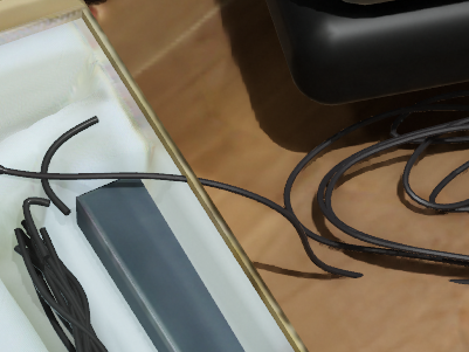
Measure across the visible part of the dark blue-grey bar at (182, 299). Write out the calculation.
True span ~ 4.2 cm
Edges: (141, 325), (205, 286)
Apparent span = sqrt((205 - 141)**2 + (325 - 286)**2) = 75 px
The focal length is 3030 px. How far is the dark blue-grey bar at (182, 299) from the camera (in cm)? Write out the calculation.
Distance from the camera = focal length * true span / apparent span = 3030 * 4.2 / 75 = 169.7 cm
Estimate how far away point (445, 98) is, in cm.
180.2
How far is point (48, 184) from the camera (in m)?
1.658
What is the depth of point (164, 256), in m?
1.640
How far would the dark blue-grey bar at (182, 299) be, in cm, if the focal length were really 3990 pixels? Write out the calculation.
Distance from the camera = focal length * true span / apparent span = 3990 * 4.2 / 75 = 223.4 cm
